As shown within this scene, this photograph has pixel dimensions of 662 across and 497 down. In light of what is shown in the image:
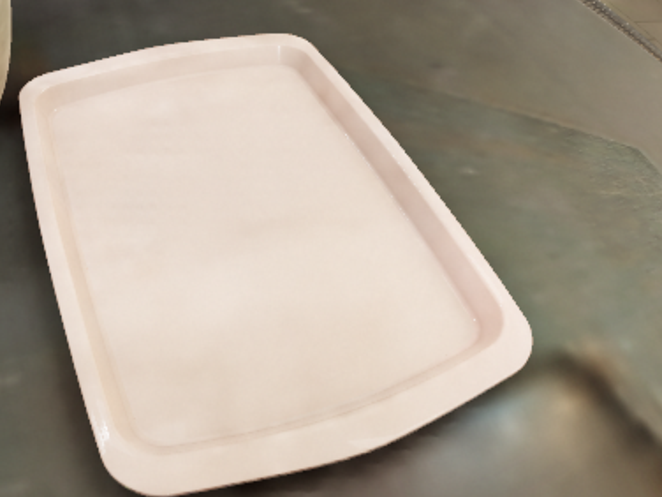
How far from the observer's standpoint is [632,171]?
1.048 ft

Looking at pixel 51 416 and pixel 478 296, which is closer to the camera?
pixel 51 416

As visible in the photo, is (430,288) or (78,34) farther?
(78,34)

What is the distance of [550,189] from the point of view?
300 mm

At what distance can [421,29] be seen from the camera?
38.6 cm

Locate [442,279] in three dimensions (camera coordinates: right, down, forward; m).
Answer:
(0.042, 0.011, 0.253)

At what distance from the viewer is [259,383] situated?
213mm

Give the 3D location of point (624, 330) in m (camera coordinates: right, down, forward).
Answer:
(0.115, 0.031, 0.249)

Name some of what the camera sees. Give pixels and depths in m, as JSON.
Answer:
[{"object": "rectangular tray", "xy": [245, 194], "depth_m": 0.270}]

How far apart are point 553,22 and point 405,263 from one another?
25.6 centimetres

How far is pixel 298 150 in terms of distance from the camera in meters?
0.292

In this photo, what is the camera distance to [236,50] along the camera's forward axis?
328 mm

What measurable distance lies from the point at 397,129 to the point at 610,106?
0.447ft

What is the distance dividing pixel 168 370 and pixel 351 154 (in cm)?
13.1

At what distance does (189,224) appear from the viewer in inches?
10.03

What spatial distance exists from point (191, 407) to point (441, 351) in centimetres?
8.6

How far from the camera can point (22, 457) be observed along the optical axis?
184mm
